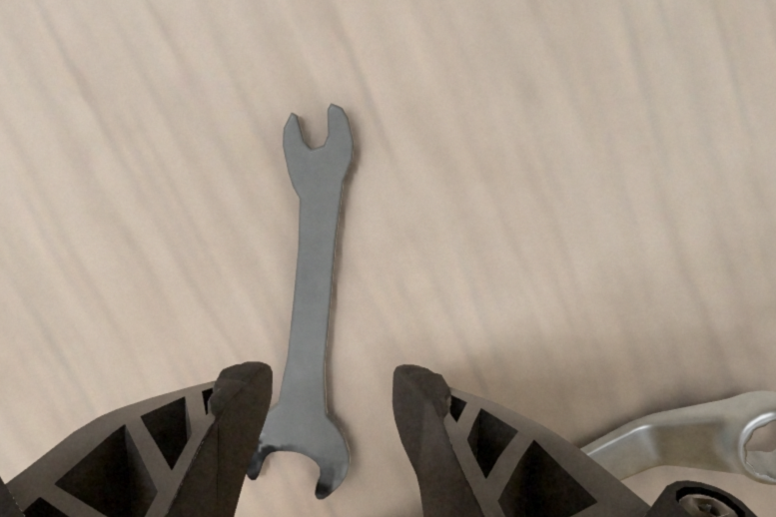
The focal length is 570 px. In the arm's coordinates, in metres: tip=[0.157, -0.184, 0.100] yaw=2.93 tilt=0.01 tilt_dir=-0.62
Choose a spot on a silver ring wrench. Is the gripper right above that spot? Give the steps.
Silver ring wrench: at (689, 430)
Where the gripper would land: (340, 322)
Gap right in the picture ≈ 0.097 m
Gap up in the picture ≈ -0.023 m
Picture right, in the arm's axes = (cos(yaw), sin(yaw)) = (cos(2.93), sin(2.93)) = (-0.978, 0.210)
Picture up, in the arm's axes = (-sin(yaw), cos(yaw)) = (-0.210, -0.978)
Move = gap right * picture right + gap up * picture up = 0.097 * (-0.978, 0.210) + (-0.023) * (-0.210, -0.978) = (-0.090, 0.043) m
New position = tip + move = (0.157, -0.184) + (-0.090, 0.043) = (0.067, -0.141) m
Length of the move = sqrt((-0.090)^2 + 0.043^2) = 0.100 m
Lined up (within 0.02 m)? 0.100 >= 0.02, so no
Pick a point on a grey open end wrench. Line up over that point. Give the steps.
Grey open end wrench: at (290, 414)
Where the gripper would land: (340, 322)
Gap right in the picture ≈ -0.014 m
Gap up in the picture ≈ -0.027 m
Picture right, in the arm's axes = (cos(yaw), sin(yaw)) = (cos(2.93), sin(2.93)) = (-0.978, 0.210)
Picture up, in the arm's axes = (-sin(yaw), cos(yaw)) = (-0.210, -0.978)
Move = gap right * picture right + gap up * picture up = -0.014 * (-0.978, 0.210) + (-0.027) * (-0.210, -0.978) = (0.019, 0.023) m
New position = tip + move = (0.157, -0.184) + (0.019, 0.023) = (0.176, -0.161) m
Length of the move = sqrt(0.019^2 + 0.023^2) = 0.030 m
Lined up before the move (within 0.02 m)? 0.030 >= 0.02, so no
